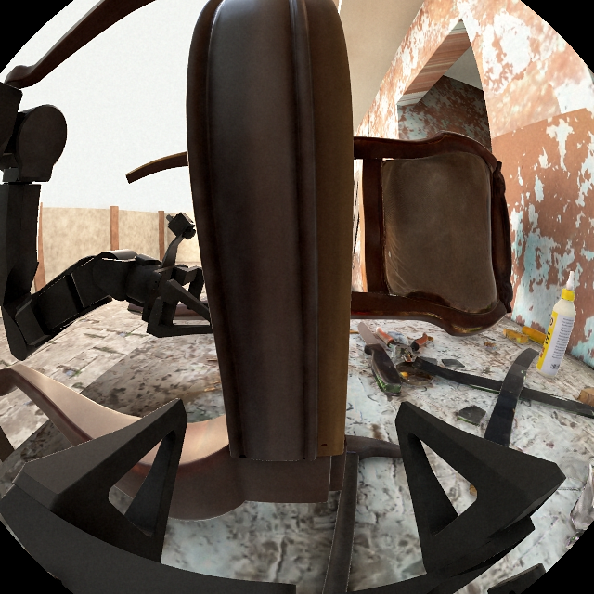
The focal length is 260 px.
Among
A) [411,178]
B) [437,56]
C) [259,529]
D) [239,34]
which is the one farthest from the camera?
[437,56]

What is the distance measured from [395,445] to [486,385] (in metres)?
0.232

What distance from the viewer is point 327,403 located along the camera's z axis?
11.9 cm

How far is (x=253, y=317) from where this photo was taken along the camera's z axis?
106mm

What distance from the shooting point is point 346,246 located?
9.9cm

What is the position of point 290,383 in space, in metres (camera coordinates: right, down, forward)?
(-0.003, 0.040, 0.114)

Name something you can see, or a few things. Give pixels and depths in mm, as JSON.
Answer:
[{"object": "dark grey scrap", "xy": [472, 415], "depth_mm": 262}, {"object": "glue bottle", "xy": [557, 347], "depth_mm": 298}, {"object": "kitchen knife", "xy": [382, 374], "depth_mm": 365}, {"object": "black strap", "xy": [492, 386], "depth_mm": 317}]

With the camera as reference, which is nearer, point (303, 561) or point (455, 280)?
point (303, 561)

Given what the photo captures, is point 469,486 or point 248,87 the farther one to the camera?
point 469,486

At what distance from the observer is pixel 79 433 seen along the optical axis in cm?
12.2

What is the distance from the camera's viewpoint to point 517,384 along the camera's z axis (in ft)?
0.980

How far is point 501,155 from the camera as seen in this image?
0.624 m

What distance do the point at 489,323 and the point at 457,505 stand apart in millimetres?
528

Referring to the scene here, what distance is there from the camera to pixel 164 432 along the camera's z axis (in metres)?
0.080

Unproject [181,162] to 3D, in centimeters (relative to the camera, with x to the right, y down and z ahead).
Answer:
(-27.3, -31.6, 50.5)

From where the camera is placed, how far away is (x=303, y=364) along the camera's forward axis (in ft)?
0.378

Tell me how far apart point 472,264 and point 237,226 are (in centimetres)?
65.8

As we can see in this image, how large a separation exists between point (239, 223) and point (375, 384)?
34.9 centimetres
